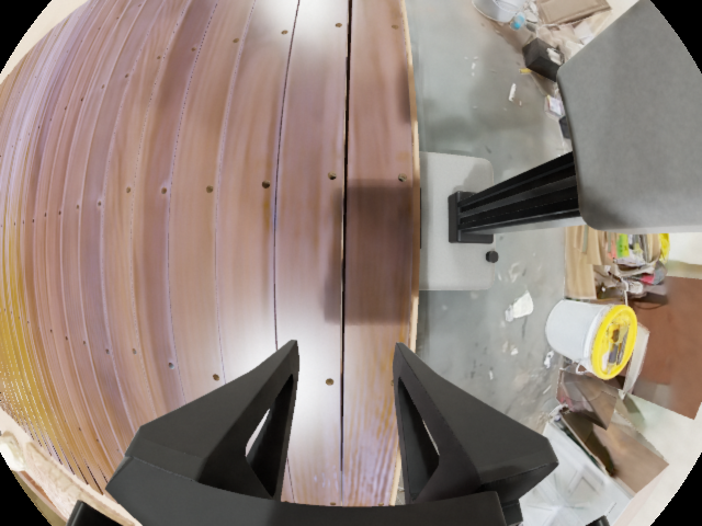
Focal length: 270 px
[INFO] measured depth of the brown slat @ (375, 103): 0.155 metres
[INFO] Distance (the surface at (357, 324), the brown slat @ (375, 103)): 0.140 metres
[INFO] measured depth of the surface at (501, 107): 1.015 metres
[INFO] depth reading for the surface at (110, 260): 0.160 metres
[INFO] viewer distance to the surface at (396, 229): 0.159 metres
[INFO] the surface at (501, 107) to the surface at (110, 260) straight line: 1.441 metres
